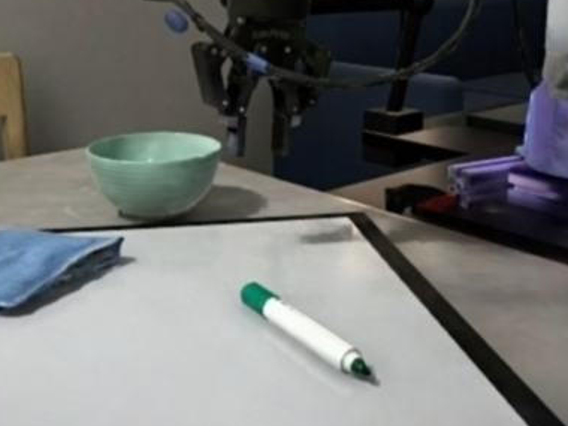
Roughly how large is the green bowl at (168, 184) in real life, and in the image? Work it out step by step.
Physical size ~ 13.2 cm
Edges: (93, 175), (215, 175)
Size in pixels = 215 - 93 = 122 px
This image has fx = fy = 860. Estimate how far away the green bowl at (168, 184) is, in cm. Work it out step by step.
Depth = focal length * physical size / size in pixels = 860 * 13.2 / 122 = 93.0 cm
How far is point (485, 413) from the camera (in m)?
0.521
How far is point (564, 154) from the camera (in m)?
0.967
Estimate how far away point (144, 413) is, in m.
0.521
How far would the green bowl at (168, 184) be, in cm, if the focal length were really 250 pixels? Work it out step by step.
Depth = focal length * physical size / size in pixels = 250 * 13.2 / 122 = 27.0 cm
